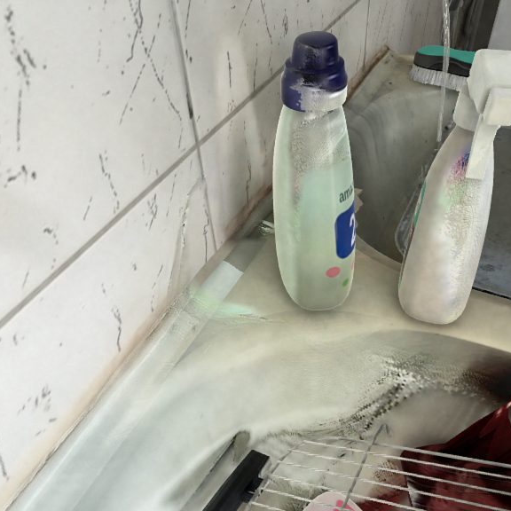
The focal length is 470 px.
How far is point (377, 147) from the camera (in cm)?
74.0
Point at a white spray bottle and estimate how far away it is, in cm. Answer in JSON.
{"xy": [441, 255], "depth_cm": 37.4}
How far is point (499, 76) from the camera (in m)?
0.288
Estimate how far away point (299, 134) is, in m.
0.357
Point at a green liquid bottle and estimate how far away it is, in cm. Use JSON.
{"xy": [310, 145], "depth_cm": 35.7}
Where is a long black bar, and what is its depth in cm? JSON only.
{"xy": [242, 489], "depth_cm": 42.3}
